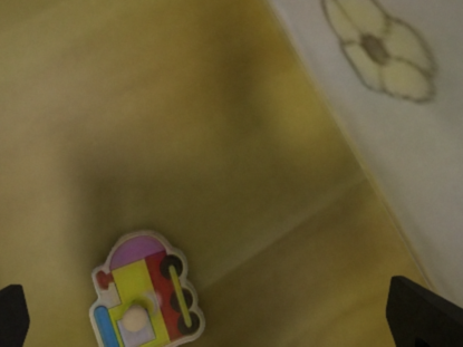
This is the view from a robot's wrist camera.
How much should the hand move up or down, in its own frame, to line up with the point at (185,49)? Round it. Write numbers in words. up: five centimetres
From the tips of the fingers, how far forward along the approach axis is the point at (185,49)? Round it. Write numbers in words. eleven centimetres
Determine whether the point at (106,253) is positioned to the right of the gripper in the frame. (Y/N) N
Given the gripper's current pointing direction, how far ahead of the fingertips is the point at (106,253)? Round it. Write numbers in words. eight centimetres
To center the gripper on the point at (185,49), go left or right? left
